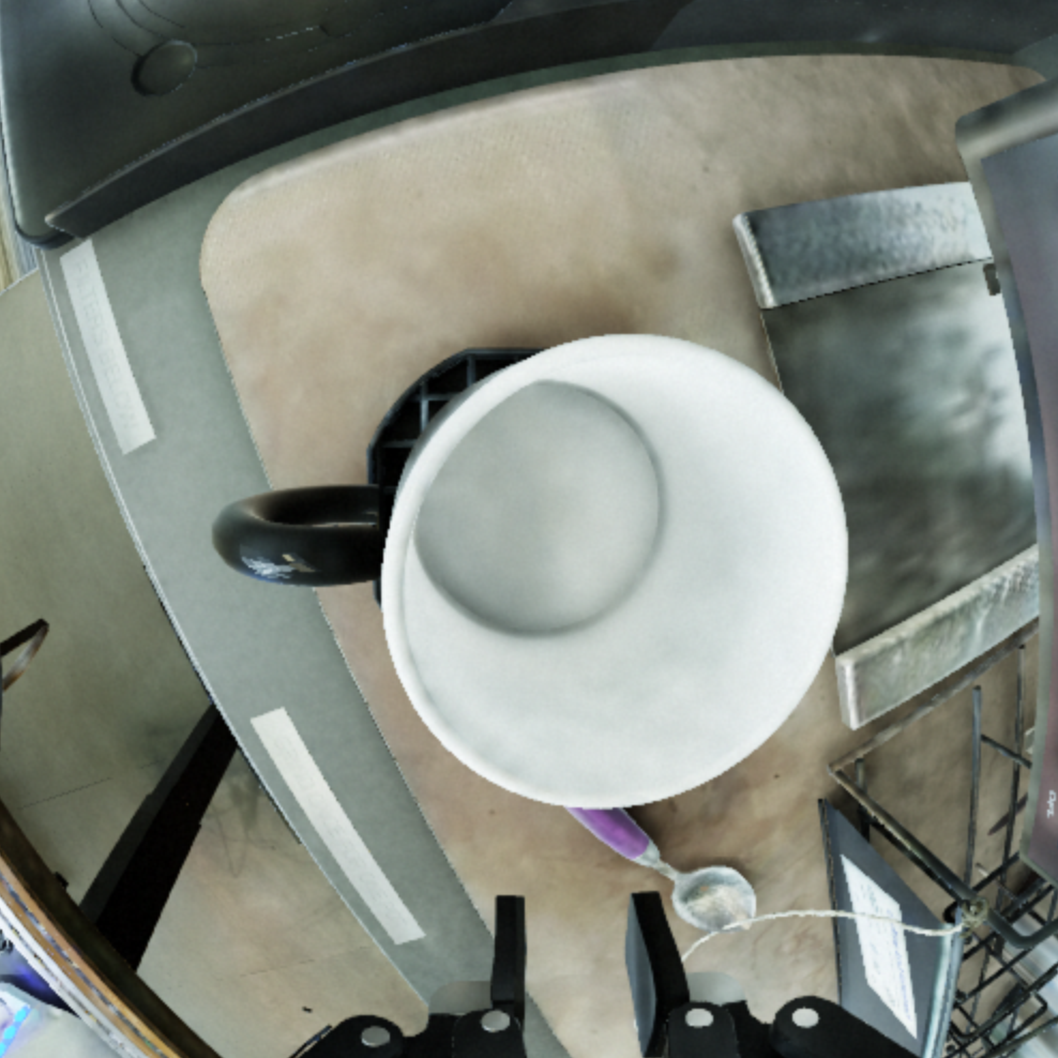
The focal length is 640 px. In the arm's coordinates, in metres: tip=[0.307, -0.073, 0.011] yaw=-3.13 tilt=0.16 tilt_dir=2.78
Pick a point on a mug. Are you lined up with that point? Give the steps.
Mug: at (645, 500)
Going straight down, the gripper lands at: (521, 749)
Gap right in the image ≈ 0.036 m
Gap up in the image ≈ 0.090 m
Image right, in the arm's axes = (cos(yaw), sin(yaw)) = (cos(-3.13), sin(-3.13)) = (-1.000, -0.012)
Image up, in the arm's axes = (-sin(yaw), cos(yaw)) = (0.012, -1.000)
Move = gap right × image right + gap up × image up = 0.036 × (-1.000, -0.012) + 0.090 × (0.012, -1.000) = (-0.035, -0.090) m
Goal = tip + move = (0.307, -0.073) + (-0.035, -0.090) = (0.272, -0.163) m
Distance to move = √((-0.035)² + (-0.090)²) = 0.097 m
Lined up (within 0.02 m)? 0.097 ≥ 0.02, so no
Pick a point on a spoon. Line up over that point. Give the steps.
Spoon: at (718, 909)
Going straight down, the gripper lands at: (521, 749)
Gap right in the image ≈ 0.096 m
Gap up in the image ≈ -0.108 m
Image right, in the arm's axes = (cos(yaw), sin(yaw)) = (cos(-3.13), sin(-3.13)) = (-1.000, -0.012)
Image up, in the arm's axes = (-sin(yaw), cos(yaw)) = (0.012, -1.000)
Move = gap right × image right + gap up × image up = 0.096 × (-1.000, -0.012) + (-0.108) × (0.012, -1.000) = (-0.097, 0.107) m
Goal = tip + move = (0.307, -0.073) + (-0.097, 0.107) = (0.210, 0.034) m
Distance to move = √((-0.097)² + 0.107²) = 0.144 m
Lined up already (within 0.02 m)? 0.144 ≥ 0.02, so no
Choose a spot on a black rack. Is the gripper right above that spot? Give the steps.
Black rack: at (902, 964)
Going straight down, the gripper lands at: (521, 749)
Gap right in the image ≈ 0.159 m
Gap up in the image ≈ -0.107 m
Image right, in the arm's axes = (cos(yaw), sin(yaw)) = (cos(-3.13), sin(-3.13)) = (-1.000, -0.012)
Image up, in the arm's axes = (-sin(yaw), cos(yaw)) = (0.012, -1.000)
Move = gap right × image right + gap up × image up = 0.159 × (-1.000, -0.012) + (-0.107) × (0.012, -1.000) = (-0.160, 0.105) m
Goal = tip + move = (0.307, -0.073) + (-0.160, 0.105) = (0.147, 0.032) m
Distance to move = √((-0.160)² + 0.105²) = 0.191 m
Lined up (within 0.02 m)? 0.191 ≥ 0.02, so no
